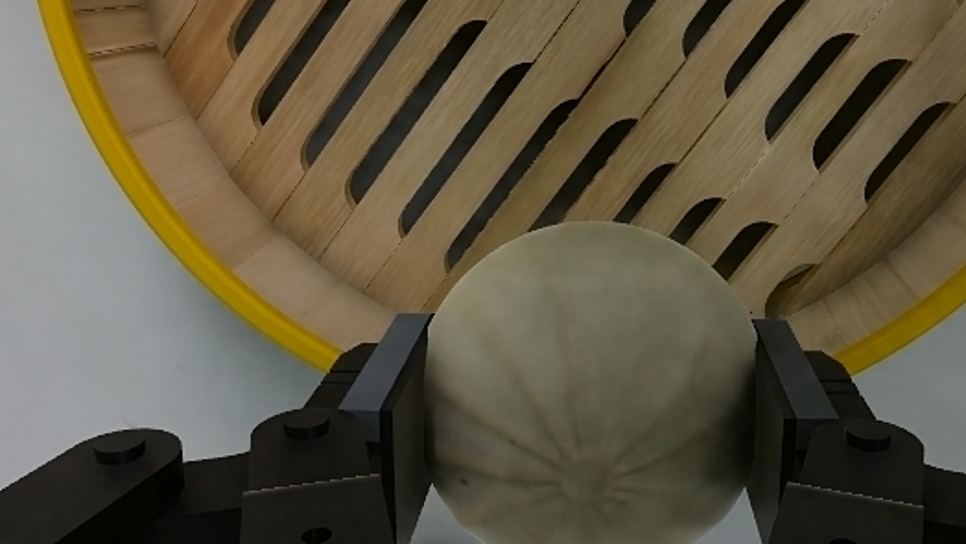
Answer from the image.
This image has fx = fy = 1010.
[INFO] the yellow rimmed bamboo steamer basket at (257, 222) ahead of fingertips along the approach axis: 8.4 cm
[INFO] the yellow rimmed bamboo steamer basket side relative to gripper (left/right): left
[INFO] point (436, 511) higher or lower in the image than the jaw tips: lower
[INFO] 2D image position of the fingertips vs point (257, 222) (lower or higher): lower
